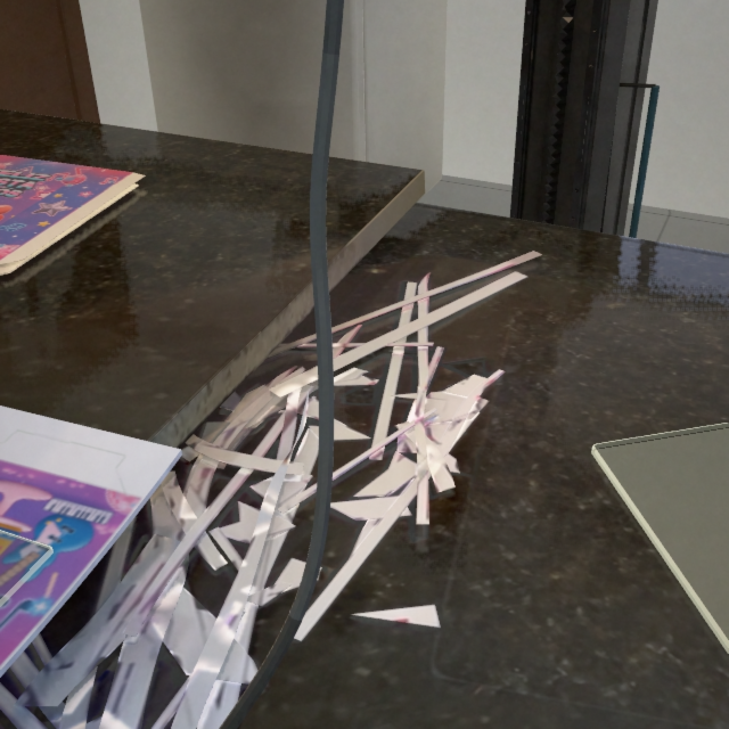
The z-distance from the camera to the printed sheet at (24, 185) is 72 centimeters.
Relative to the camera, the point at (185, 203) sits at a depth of 70 centimeters.
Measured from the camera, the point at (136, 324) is 56 centimeters away.
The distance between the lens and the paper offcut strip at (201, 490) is 49 centimeters.
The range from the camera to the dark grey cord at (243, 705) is 23 centimeters.
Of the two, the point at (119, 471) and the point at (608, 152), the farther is the point at (608, 152).
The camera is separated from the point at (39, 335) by 55 centimeters.
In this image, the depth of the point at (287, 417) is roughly 53 centimeters.
